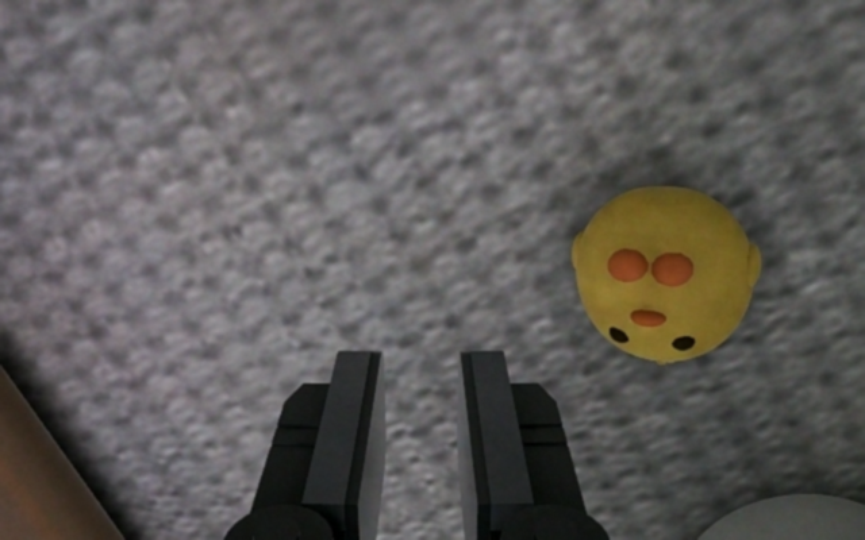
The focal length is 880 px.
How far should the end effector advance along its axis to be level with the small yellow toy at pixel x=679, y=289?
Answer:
3.3 cm
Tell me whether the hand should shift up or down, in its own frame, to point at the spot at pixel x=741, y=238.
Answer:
up
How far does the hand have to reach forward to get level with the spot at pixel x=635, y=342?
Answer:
3.7 cm
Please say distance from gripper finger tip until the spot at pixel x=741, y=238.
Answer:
7.3 cm
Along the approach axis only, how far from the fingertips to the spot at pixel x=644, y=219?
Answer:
4.0 cm
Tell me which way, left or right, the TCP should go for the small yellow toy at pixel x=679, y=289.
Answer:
right
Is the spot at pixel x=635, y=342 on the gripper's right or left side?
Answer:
right
